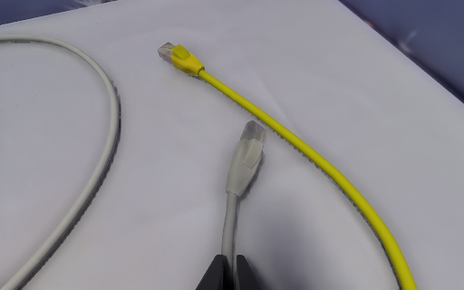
claw alignment to the yellow network cable near x=344, y=184: right: 60 millimeters, up: 27 millimeters
the light gray cable plug near x=252, y=135 lateral offset from the gripper axis: right: 12 millimeters
forward distance from the gripper tips along the gripper's axis to the light gray cable plug near x=252, y=135: 42 millimeters
the yellow network cable near x=344, y=184 distance to camera: 117 millimeters
side shift to align with the yellow cable plug near x=172, y=53: left: 43 millimeters
TCP advance needed to reach the yellow cable plug near x=172, y=53: 94 millimeters
